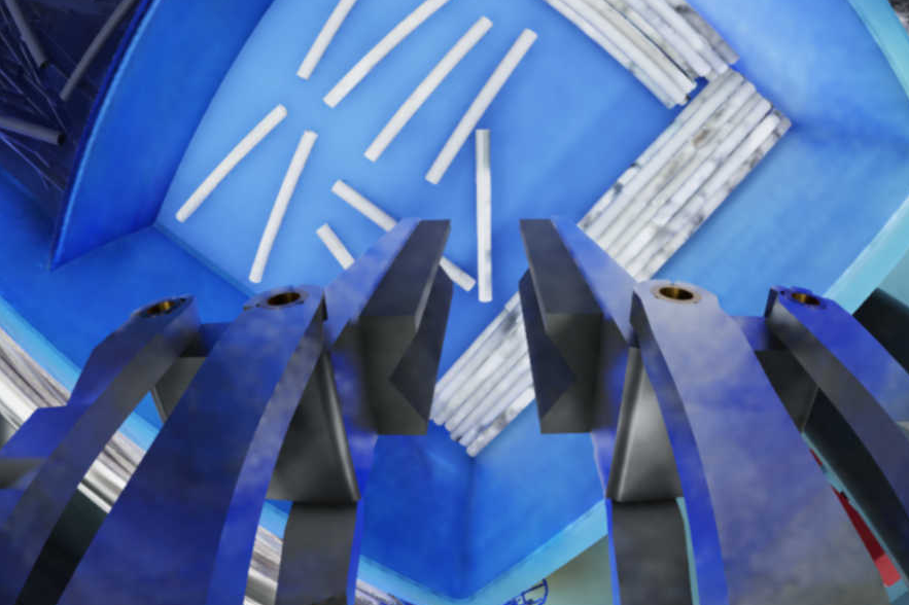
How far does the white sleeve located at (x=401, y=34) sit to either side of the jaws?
2.7cm to the left

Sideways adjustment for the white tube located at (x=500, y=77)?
0.5cm to the right

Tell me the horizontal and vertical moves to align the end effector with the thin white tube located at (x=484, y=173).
0.1cm to the left, 1.6cm up

